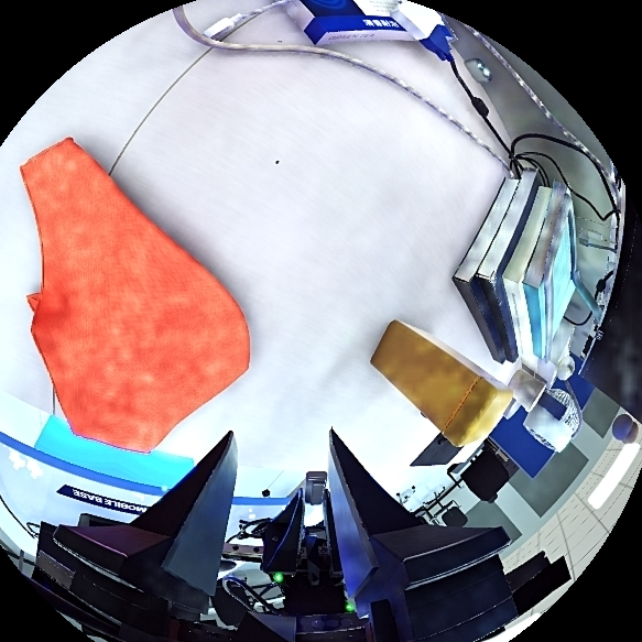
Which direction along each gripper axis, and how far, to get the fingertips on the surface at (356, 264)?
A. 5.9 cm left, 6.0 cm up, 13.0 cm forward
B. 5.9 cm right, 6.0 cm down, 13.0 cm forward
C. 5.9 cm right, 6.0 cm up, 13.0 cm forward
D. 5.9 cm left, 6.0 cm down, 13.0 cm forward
C. 5.9 cm right, 6.0 cm up, 13.0 cm forward
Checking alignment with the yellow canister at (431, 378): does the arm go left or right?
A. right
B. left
A. right
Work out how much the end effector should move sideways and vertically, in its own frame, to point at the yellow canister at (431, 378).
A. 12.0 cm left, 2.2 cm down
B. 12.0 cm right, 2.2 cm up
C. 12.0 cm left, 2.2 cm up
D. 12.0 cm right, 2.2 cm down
D. 12.0 cm right, 2.2 cm down
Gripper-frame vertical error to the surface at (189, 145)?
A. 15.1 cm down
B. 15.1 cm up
B. 15.1 cm up
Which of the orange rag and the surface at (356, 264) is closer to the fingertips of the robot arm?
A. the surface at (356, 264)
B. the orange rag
B. the orange rag
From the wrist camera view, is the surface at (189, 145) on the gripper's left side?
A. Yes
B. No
A. Yes
